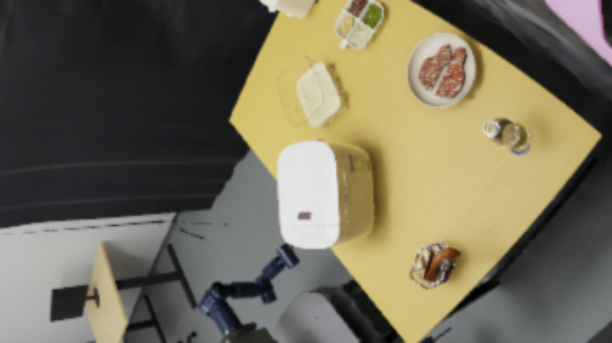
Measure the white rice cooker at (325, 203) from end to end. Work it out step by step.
Actual size ≈ 29.0 cm
Edge pixels: (325, 141), (325, 247)
Size in the image = 247 − 141 = 106 px
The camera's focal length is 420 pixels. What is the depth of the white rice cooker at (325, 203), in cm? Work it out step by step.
Distance = focal length × actual size / size in the image = 420 × 29.0 / 106 = 114.9 cm
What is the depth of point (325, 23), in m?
1.34
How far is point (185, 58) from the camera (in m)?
1.96
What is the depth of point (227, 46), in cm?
202.3
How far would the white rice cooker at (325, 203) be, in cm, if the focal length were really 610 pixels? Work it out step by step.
Distance = focal length × actual size / size in the image = 610 × 29.0 / 106 = 166.9 cm
